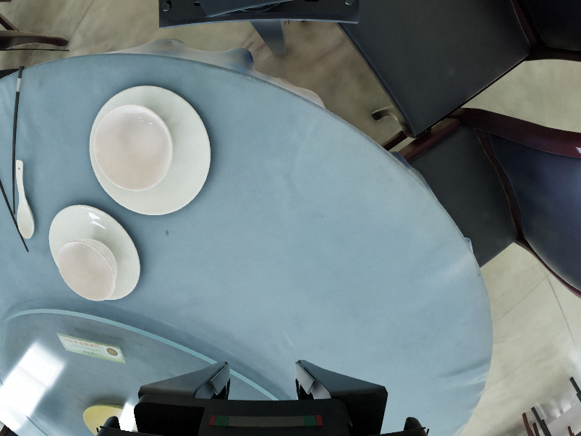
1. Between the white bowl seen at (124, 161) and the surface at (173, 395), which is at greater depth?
the white bowl seen at (124, 161)
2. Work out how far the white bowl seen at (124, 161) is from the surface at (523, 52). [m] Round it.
0.91 m
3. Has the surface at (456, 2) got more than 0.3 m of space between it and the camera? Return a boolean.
true
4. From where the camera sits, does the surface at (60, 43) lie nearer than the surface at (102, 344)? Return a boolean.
false
